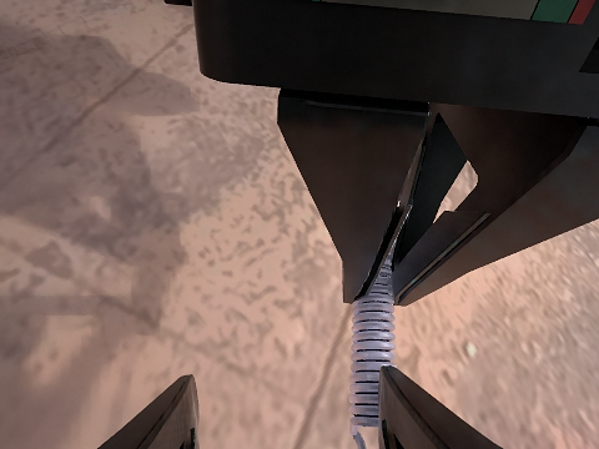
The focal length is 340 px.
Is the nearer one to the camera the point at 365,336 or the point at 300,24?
the point at 300,24

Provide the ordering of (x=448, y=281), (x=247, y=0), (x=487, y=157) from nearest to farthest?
1. (x=247, y=0)
2. (x=487, y=157)
3. (x=448, y=281)

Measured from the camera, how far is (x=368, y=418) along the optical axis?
0.299 feet

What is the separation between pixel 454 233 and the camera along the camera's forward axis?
7.0cm

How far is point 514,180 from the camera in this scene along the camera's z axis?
2.24 inches

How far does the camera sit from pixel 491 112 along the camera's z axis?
0.067 m

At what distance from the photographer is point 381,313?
0.102 m

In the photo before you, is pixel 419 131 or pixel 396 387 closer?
pixel 419 131

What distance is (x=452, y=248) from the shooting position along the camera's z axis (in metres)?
0.075

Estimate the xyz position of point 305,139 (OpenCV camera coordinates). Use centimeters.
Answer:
(0.1, -1.2, 4.9)

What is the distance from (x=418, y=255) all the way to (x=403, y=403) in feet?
0.114

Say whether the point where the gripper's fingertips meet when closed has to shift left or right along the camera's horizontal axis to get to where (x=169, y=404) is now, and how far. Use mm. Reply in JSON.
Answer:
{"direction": "left", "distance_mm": 24}

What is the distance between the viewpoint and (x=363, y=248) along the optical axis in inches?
2.98

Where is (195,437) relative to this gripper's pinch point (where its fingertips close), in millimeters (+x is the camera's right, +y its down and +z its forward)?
(-21, 6, -8)

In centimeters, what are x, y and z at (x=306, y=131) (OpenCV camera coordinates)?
(0.1, -1.3, 4.8)

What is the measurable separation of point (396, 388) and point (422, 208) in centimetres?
5.3

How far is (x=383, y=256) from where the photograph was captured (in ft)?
0.255

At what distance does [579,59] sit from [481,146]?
31mm

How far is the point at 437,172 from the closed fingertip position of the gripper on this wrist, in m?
0.075

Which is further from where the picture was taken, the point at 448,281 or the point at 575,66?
the point at 448,281

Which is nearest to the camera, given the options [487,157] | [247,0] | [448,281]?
[247,0]

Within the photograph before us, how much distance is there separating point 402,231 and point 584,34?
74 millimetres

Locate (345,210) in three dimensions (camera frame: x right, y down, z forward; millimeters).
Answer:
(8, -3, 63)

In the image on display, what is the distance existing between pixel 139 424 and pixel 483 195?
0.256ft

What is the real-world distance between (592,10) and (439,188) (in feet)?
0.224

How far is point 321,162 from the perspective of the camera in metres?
0.053
